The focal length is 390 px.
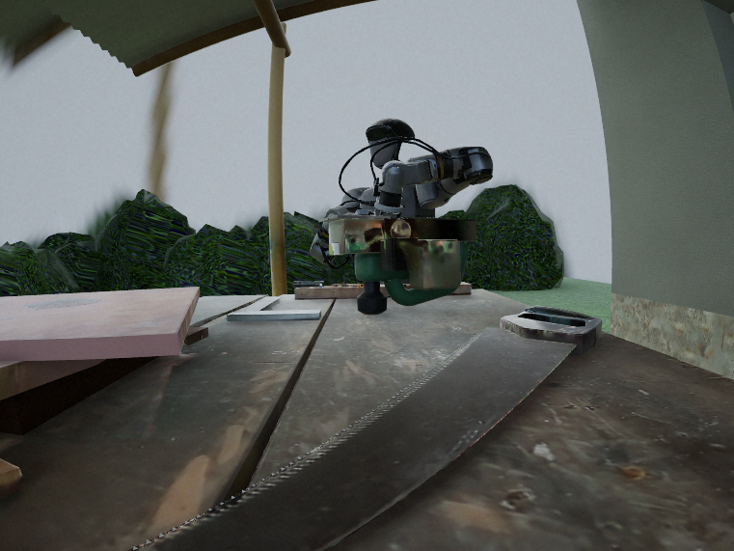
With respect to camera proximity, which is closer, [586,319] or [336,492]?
[336,492]

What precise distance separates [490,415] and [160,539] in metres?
0.184

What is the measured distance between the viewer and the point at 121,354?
0.190 metres

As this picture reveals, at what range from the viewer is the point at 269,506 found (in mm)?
134

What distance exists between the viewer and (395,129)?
986 millimetres

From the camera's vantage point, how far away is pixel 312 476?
0.158 m

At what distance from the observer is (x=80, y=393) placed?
0.231m

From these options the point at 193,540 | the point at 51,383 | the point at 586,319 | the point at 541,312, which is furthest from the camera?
the point at 541,312

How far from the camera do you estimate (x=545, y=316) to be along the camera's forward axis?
44.6cm

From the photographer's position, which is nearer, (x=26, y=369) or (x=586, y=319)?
(x=26, y=369)

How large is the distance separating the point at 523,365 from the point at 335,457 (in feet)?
0.619

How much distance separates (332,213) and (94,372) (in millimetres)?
841

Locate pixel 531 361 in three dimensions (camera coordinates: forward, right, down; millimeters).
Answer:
(302, 140, 73)

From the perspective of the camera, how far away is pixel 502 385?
256mm

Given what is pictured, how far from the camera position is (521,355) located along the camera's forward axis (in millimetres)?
321

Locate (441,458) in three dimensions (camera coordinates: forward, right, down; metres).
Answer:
(0.168, 0.036, 0.088)

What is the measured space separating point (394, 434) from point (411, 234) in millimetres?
450

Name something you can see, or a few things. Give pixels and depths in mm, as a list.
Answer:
- black handled hand saw (363,474): 159 mm
- l-shaped metal bracket (246,313): 608 mm
- red wooden board (34,332): 185 mm
- electric planer (425,261): 593 mm
- brown wooden batten (307,295): 863 mm
